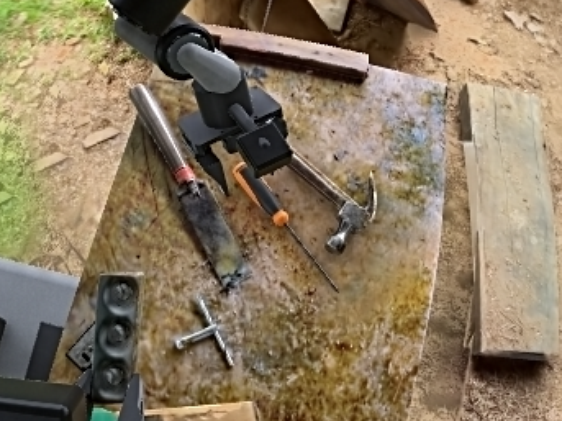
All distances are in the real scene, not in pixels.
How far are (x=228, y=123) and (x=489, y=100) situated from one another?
1.401 m

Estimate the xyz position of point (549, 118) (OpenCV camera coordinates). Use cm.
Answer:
(94.3, -34.2, 187.2)

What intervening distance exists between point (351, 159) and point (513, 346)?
909 mm

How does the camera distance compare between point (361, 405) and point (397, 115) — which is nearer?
point (361, 405)

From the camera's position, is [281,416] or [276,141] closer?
[276,141]

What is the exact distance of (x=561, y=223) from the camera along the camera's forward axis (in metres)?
1.720

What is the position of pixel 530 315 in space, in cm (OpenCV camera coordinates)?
(70.4, 28.0, 150.0)

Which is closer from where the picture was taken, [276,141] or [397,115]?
[276,141]

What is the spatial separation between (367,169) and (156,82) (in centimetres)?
36.6

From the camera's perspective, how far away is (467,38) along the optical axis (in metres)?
1.977

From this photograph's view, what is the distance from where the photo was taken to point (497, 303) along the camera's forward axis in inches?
59.34

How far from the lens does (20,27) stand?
6.248 ft

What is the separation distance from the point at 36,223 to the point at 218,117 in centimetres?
123.6

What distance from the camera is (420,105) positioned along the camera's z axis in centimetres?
92.2

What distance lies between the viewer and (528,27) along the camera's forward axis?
2031 millimetres

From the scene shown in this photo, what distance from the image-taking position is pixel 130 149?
2.829ft

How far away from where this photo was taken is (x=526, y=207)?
1626 mm
